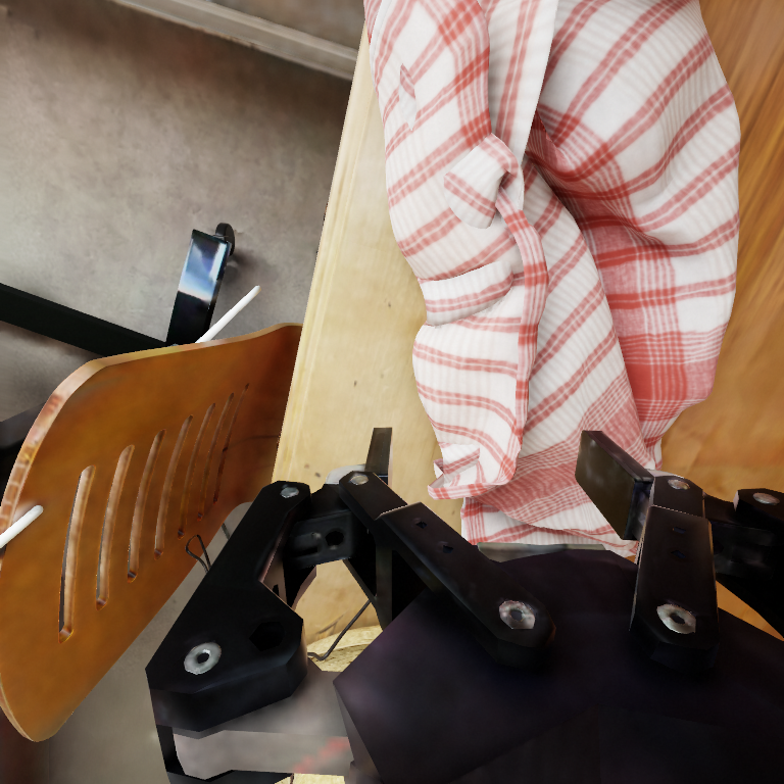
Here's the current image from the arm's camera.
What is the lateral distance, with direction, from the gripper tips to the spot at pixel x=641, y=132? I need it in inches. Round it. Should be 3 in to the right.
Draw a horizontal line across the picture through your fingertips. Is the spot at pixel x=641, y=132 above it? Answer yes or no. Yes.
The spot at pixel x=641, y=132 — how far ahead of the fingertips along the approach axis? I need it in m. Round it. About 0.08 m.
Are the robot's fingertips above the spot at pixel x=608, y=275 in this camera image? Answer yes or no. No.
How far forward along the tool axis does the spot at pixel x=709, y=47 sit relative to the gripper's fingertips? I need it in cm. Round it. Roughly 11 cm ahead of the tips.
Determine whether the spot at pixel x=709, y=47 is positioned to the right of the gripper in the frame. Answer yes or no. Yes
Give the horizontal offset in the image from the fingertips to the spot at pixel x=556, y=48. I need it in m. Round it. 0.04 m to the right or so.
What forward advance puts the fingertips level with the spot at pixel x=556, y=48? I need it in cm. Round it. 10 cm more.
